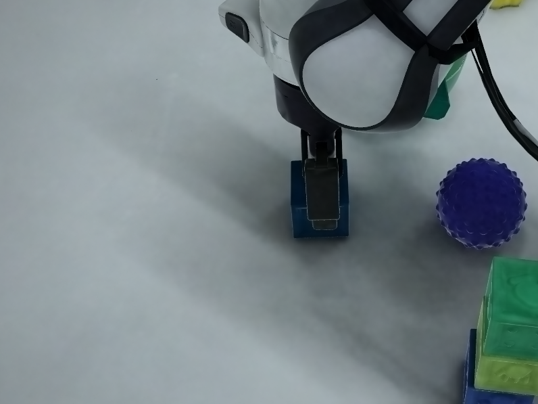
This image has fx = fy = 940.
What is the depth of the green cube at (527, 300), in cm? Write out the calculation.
True size ≈ 7.4 cm
Edges: (521, 358), (532, 260)
Size in the image = √((532 − 521)² + (358 − 260)²) = 99 px
Depth = focal length × true size / size in the image = 940 × 7.4 / 99 = 70.3 cm
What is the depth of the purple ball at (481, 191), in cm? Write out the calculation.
True size ≈ 8.4 cm
Edges: (479, 249), (483, 159)
Size in the image = √((483 − 479)² + (249 − 159)²) = 90 px
Depth = focal length × true size / size in the image = 940 × 8.4 / 90 = 87.7 cm
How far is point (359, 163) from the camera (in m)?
0.97
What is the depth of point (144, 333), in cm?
84.1
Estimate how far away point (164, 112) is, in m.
1.02
